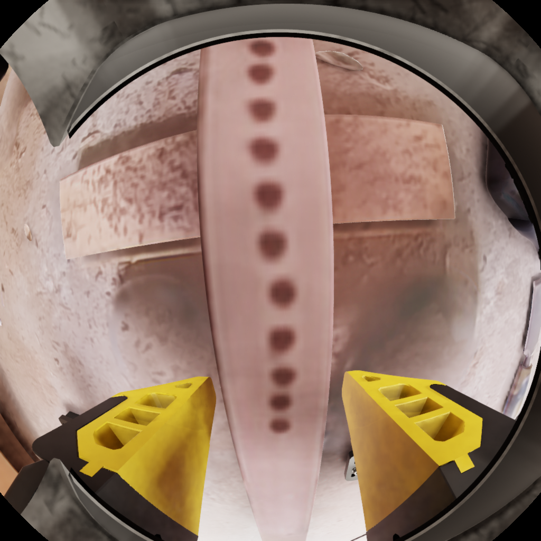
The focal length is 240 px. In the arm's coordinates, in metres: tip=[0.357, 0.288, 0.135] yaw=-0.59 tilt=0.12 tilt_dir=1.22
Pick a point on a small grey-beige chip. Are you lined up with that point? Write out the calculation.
Small grey-beige chip: at (340, 61)
Where the gripper would land: (280, 311)
Error right in the image ≈ 0.066 m
Error up in the image ≈ 0.218 m
Image right, in the arm's axes = (cos(yaw), sin(yaw)) = (cos(-0.59), sin(-0.59)) = (0.831, -0.556)
Image up, in the arm's axes = (-sin(yaw), cos(yaw)) = (0.556, 0.831)
Move = error right * image right + error up * image up = 0.066 * (0.831, -0.556) + 0.218 * (0.556, 0.831) = (0.176, 0.144) m
New position = tip + move = (0.357, 0.288) + (0.176, 0.144) = (0.533, 0.432) m
Length of the move = sqrt(0.176^2 + 0.144^2) = 0.227 m
Lined up (within 0.02 m)? 0.227 >= 0.02, so no
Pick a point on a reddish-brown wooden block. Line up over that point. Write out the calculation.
Reddish-brown wooden block: at (114, 194)
Where the gripper would land: (280, 311)
Error right in the image ≈ -0.133 m
Error up in the image ≈ 0.100 m
Image right, in the arm's axes = (cos(yaw), sin(yaw)) = (cos(-0.59), sin(-0.59)) = (0.831, -0.556)
Image up, in the arm's axes = (-sin(yaw), cos(yaw)) = (0.556, 0.831)
Move = error right * image right + error up * image up = -0.133 * (0.831, -0.556) + 0.100 * (0.556, 0.831) = (-0.055, 0.157) m
New position = tip + move = (0.357, 0.288) + (-0.055, 0.157) = (0.302, 0.445) m
Length of the move = sqrt((-0.055)^2 + 0.157^2) = 0.166 m
Lined up already (within 0.02 m)? 0.166 >= 0.02, so no
